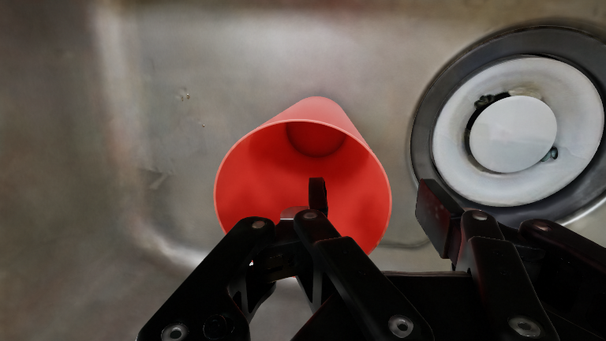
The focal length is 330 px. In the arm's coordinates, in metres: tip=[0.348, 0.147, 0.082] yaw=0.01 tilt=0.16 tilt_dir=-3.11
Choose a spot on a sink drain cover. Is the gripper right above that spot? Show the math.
Sink drain cover: pixel (542, 136)
Going straight down, the gripper lands at: (366, 161)
Error right in the picture ≈ 0.162 m
Error up in the picture ≈ -0.010 m (as if seen from straight overhead; perspective puts the point's pixel above the landing spot)
Picture right, in the arm's axes = (cos(yaw), sin(yaw)) = (cos(0.01), sin(0.01)) = (1.000, 0.010)
Picture up, in the arm's axes = (-sin(yaw), cos(yaw)) = (-0.010, 1.000)
Move = error right × picture right + error up × picture up = 0.162 × (1.000, 0.010) + (-0.010) × (-0.010, 1.000) = (0.162, -0.008) m
Target = tip + move = (0.348, 0.147) + (0.162, -0.008) = (0.510, 0.139) m
Length of the move = √(0.162² + (-0.008)²) = 0.162 m
Lined up (within 0.02 m)? 0.162 ≥ 0.02, so no
